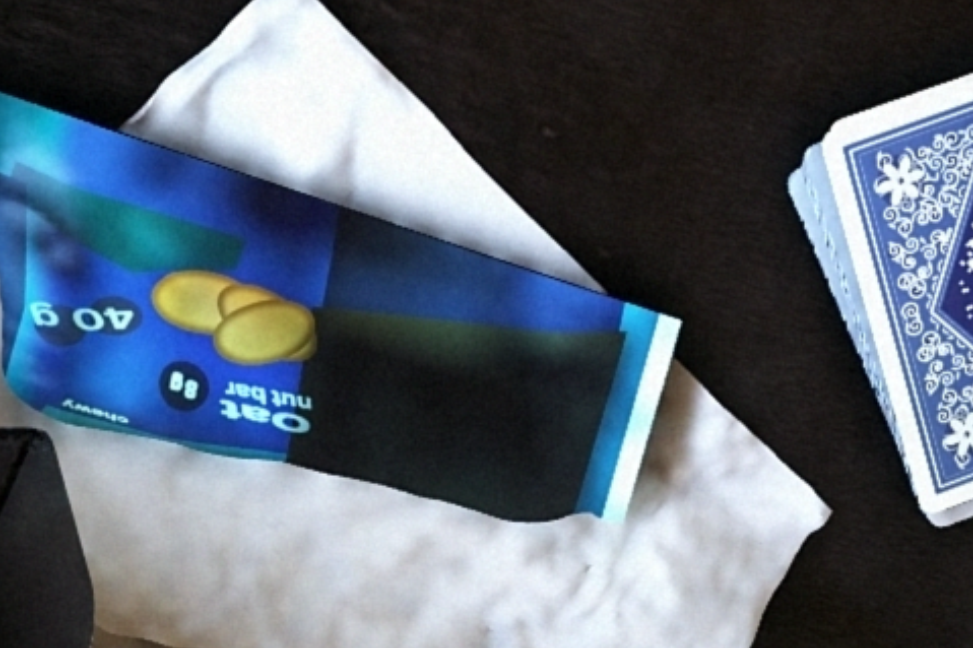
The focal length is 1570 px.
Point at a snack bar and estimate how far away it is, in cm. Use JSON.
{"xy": [311, 313], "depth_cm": 30.1}
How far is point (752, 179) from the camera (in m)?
0.329
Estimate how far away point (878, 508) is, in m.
0.353
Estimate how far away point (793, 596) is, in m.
0.354
